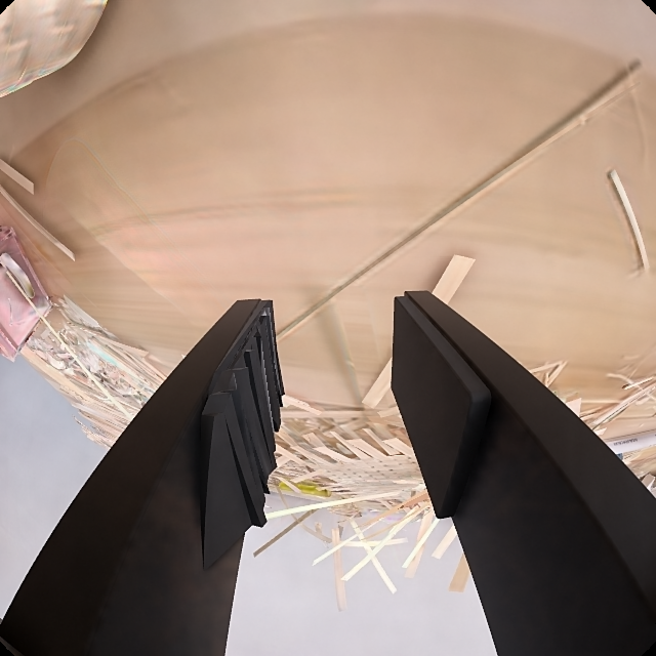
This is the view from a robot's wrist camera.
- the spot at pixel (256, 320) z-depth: 6 cm
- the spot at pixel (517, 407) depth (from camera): 3 cm
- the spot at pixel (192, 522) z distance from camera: 3 cm
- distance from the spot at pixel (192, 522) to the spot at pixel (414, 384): 5 cm
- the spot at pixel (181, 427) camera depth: 3 cm
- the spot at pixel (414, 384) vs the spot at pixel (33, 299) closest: the spot at pixel (414, 384)
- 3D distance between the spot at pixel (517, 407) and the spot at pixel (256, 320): 5 cm
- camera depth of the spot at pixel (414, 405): 6 cm
